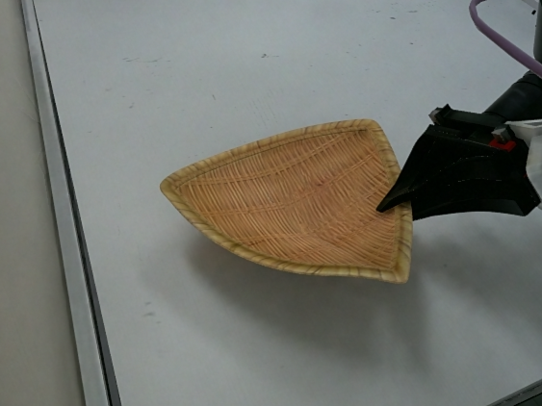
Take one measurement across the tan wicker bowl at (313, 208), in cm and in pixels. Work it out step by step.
Actual size ≈ 21.7 cm
Opposite edges: (163, 179), (411, 204)
Size in pixels = sqrt((411 - 163)^2 + (204 - 179)^2) = 249 px
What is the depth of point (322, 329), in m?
0.415
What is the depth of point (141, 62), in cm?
66.5
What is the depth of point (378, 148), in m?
0.483
